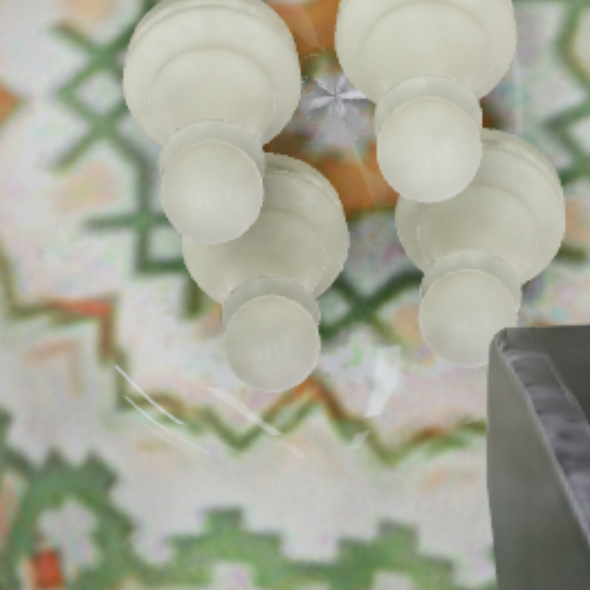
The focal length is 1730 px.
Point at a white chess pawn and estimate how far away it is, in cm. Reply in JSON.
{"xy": [420, 81], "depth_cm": 14.0}
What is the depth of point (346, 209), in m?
0.171
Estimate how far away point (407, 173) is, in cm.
13.6
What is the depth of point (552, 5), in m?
0.154
